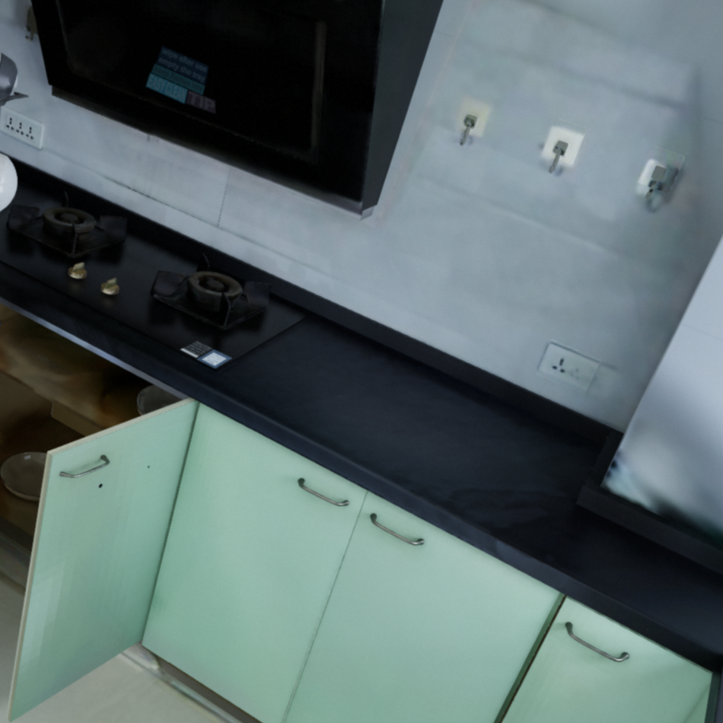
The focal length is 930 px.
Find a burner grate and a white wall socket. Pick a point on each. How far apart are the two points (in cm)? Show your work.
Burner grate: at (170, 284), depth ≈ 210.2 cm
White wall socket: at (559, 360), depth ≈ 201.3 cm
Gap in the image plane ≈ 87.2 cm
Depth gap = 210.2 - 201.3 = 8.9 cm
Distance = sqrt(gap in the image plane^2 + depth gap^2) = sqrt(87.2^2 + 8.9^2) = 87.7 cm
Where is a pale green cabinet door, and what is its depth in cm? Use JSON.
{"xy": [74, 600], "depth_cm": 186.9}
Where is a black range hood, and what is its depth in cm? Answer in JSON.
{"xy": [297, 86], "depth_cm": 188.9}
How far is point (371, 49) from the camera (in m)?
1.742
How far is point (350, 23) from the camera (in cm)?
172.8
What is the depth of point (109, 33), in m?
2.089
